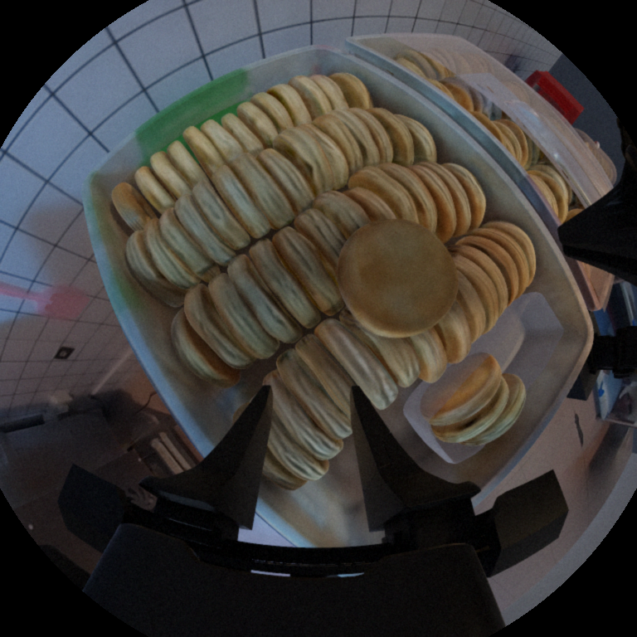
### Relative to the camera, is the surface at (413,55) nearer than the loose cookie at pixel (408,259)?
no

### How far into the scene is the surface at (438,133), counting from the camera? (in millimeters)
220 millimetres

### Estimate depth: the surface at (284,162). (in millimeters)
213 millimetres

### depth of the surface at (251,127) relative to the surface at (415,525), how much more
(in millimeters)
193 millimetres

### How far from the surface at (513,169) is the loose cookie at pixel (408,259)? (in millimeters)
230 millimetres

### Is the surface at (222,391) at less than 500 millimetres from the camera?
yes

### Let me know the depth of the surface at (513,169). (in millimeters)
204 millimetres

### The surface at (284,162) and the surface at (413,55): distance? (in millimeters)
387 millimetres

